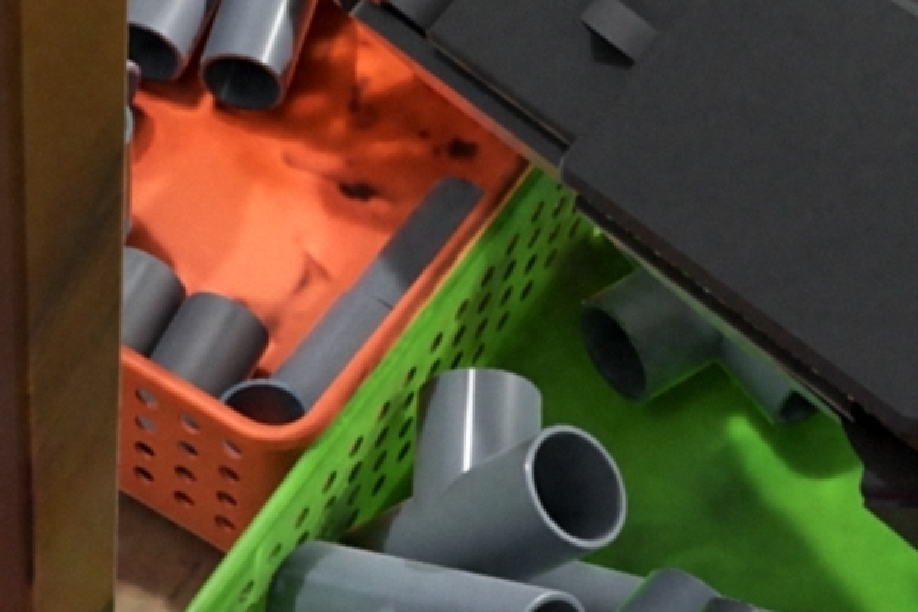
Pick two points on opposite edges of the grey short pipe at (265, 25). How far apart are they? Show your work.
Real size ≈ 3.0 cm
Edges: (218, 9), (303, 38)
Apparent size = √((303 - 218)² + (38 - 9)²) = 90 px
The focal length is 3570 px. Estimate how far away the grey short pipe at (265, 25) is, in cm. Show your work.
Distance from the camera = focal length · real size / apparent size = 3570 · 3.0 / 90 = 119.0 cm
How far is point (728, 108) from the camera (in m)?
0.823
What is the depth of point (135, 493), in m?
1.120
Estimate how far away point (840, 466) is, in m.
1.144
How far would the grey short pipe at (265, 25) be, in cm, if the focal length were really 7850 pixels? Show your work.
Distance from the camera = focal length · real size / apparent size = 7850 · 3.0 / 90 = 261.7 cm
